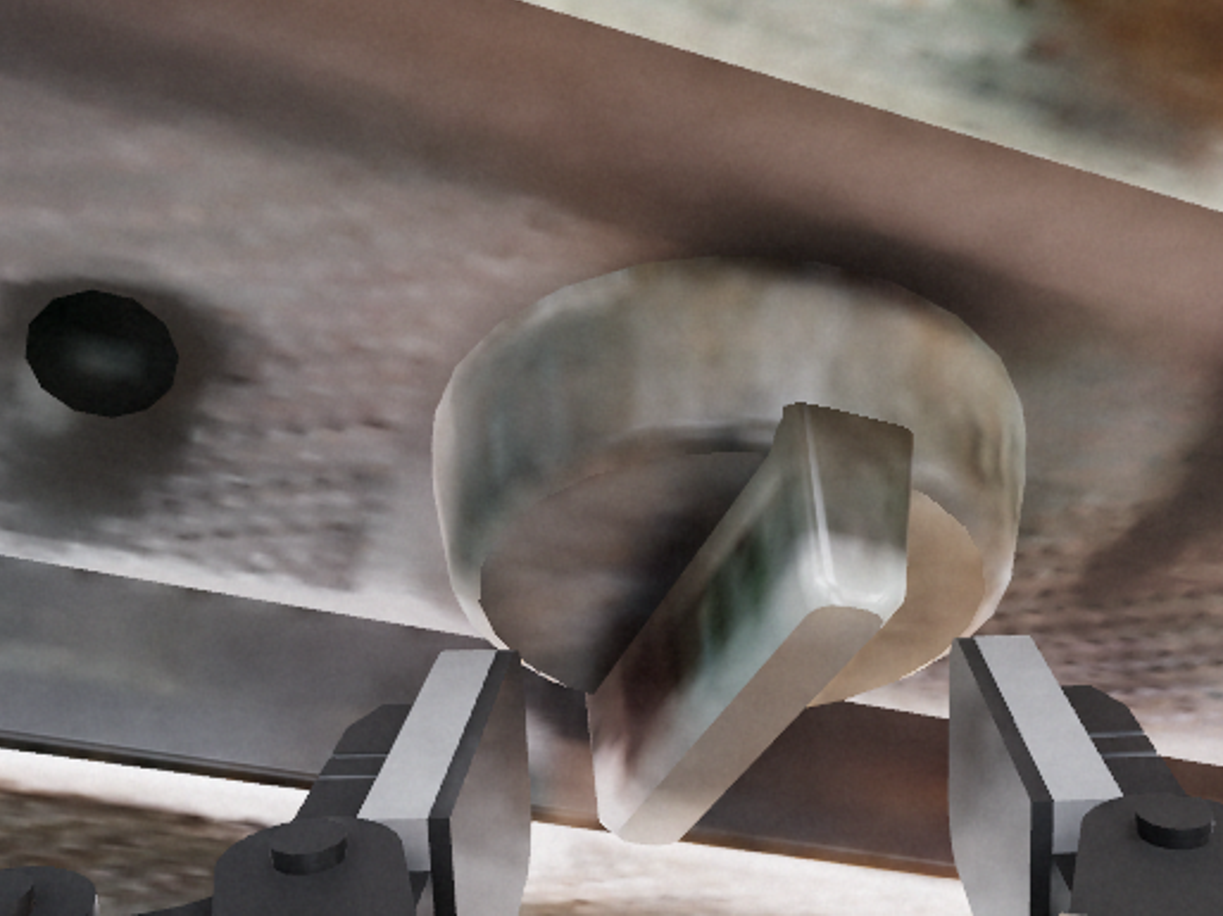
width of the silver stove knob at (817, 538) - 2.4 inches
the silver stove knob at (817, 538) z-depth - 5.6 inches
